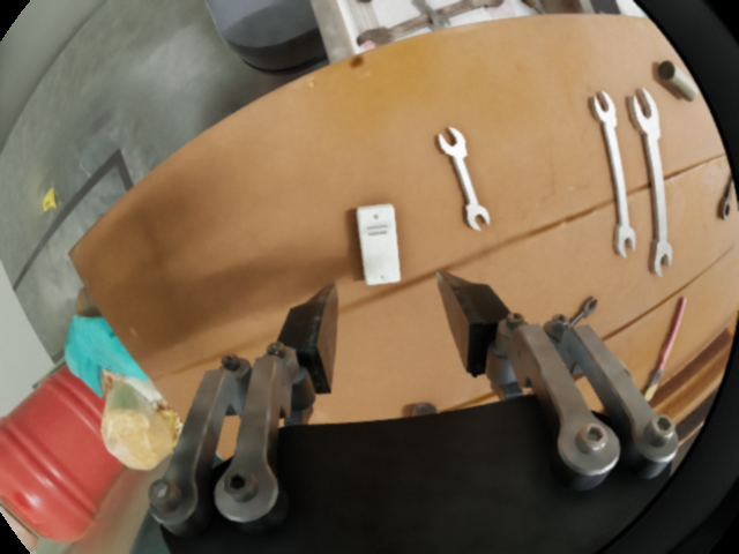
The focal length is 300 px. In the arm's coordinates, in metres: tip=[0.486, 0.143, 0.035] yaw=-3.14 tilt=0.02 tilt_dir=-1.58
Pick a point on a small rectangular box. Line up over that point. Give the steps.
Small rectangular box: at (382, 252)
Where the gripper would land: (382, 257)
Gap right in the image: about 0.000 m
Gap up in the image: about 0.003 m
Image right, in the arm's axes = (cos(yaw), sin(yaw)) = (cos(-3.14), sin(-3.14)) = (-1.000, -0.002)
Image up, in the arm's axes = (-sin(yaw), cos(yaw)) = (0.002, -1.000)
Move = gap right * image right + gap up * image up = 0.000 * (-1.000, -0.002) + 0.003 * (0.002, -1.000) = (0.000, -0.003) m
Target = tip + move = (0.486, 0.143) + (0.000, -0.003) = (0.486, 0.140) m
Distance to move = sqrt(0.000^2 + (-0.003)^2) = 0.003 m
Lined up before moving (within 0.02 m)? 0.003 < 0.02, so yes
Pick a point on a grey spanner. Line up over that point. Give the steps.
Grey spanner: at (658, 195)
Where the gripper would land: (382, 257)
Gap right in the image: about 0.249 m
Gap up in the image: about 0.029 m
Image right, in the arm's axes = (cos(yaw), sin(yaw)) = (cos(-3.14), sin(-3.14)) = (-1.000, -0.002)
Image up, in the arm's axes = (-sin(yaw), cos(yaw)) = (0.002, -1.000)
Move = gap right * image right + gap up * image up = 0.249 * (-1.000, -0.002) + 0.029 * (0.002, -1.000) = (-0.249, -0.029) m
Target = tip + move = (0.486, 0.143) + (-0.249, -0.029) = (0.237, 0.114) m
Distance to move = sqrt((-0.249)^2 + (-0.029)^2) = 0.251 m
Lined up before moving (within 0.02 m)? 0.251 >= 0.02, so no
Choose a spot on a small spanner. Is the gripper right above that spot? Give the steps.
Small spanner: at (463, 174)
Where the gripper would land: (382, 257)
Gap right in the image: about 0.056 m
Gap up in the image: about 0.044 m
Image right, in the arm's axes = (cos(yaw), sin(yaw)) = (cos(-3.14), sin(-3.14)) = (-1.000, -0.002)
Image up, in the arm's axes = (-sin(yaw), cos(yaw)) = (0.002, -1.000)
Move = gap right * image right + gap up * image up = 0.056 * (-1.000, -0.002) + 0.044 * (0.002, -1.000) = (-0.056, -0.044) m
Target = tip + move = (0.486, 0.143) + (-0.056, -0.044) = (0.430, 0.099) m
Distance to move = sqrt((-0.056)^2 + (-0.044)^2) = 0.071 m
Lined up (within 0.02 m)? 0.071 >= 0.02, so no
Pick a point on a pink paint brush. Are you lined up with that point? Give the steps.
Pink paint brush: at (674, 326)
Where the gripper would land: (382, 257)
Gap right in the image: about 0.345 m
Gap up in the image: about -0.126 m
Image right, in the arm's axes = (cos(yaw), sin(yaw)) = (cos(-3.14), sin(-3.14)) = (-1.000, -0.002)
Image up, in the arm's axes = (-sin(yaw), cos(yaw)) = (0.002, -1.000)
Move = gap right * image right + gap up * image up = 0.345 * (-1.000, -0.002) + (-0.126) * (0.002, -1.000) = (-0.345, 0.125) m
Target = tip + move = (0.486, 0.143) + (-0.345, 0.125) = (0.141, 0.268) m
Distance to move = sqrt((-0.345)^2 + 0.125^2) = 0.367 m
Lined up (within 0.02 m)? 0.367 >= 0.02, so no
